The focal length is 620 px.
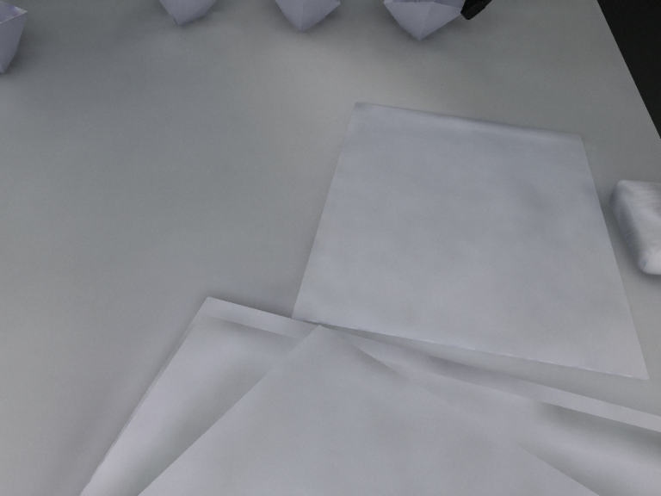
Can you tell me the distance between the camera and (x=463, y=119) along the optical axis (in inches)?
23.67

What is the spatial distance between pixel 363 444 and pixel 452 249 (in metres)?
0.178

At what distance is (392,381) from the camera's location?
355 millimetres

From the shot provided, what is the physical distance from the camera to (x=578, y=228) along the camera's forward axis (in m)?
0.479

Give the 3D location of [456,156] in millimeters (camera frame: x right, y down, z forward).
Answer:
(111, -81, 549)

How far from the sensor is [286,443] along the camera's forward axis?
0.320 m

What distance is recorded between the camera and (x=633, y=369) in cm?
37.5

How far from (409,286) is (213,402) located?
15.3 centimetres

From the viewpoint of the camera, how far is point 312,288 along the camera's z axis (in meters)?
0.412

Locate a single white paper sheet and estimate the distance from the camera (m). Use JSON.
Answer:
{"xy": [476, 229], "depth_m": 0.471}

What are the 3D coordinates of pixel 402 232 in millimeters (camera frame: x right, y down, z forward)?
(53, -12, 463)

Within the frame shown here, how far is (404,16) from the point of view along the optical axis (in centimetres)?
73.3

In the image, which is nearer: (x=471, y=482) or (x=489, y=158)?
(x=471, y=482)

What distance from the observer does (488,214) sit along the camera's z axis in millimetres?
486

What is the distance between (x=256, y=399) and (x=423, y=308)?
4.99 inches

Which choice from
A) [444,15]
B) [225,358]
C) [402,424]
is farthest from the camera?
[444,15]

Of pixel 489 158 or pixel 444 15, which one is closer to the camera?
pixel 489 158

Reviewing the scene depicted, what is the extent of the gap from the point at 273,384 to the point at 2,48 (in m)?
0.460
